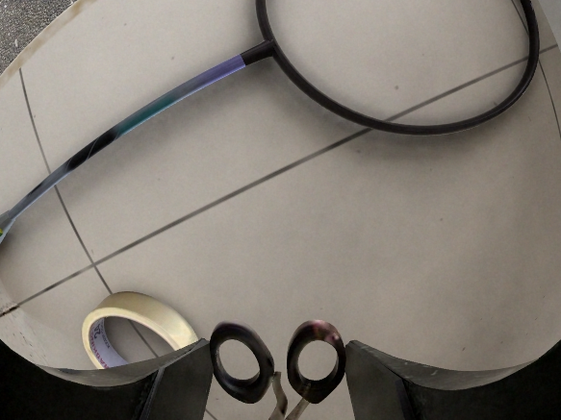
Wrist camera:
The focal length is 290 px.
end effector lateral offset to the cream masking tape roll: 141 millimetres to the left
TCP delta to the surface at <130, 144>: 94 millimetres to the left / 65 millimetres up / 86 millimetres forward
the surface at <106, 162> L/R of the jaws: Left
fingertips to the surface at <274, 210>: 81 millimetres
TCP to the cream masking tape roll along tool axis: 28 millimetres
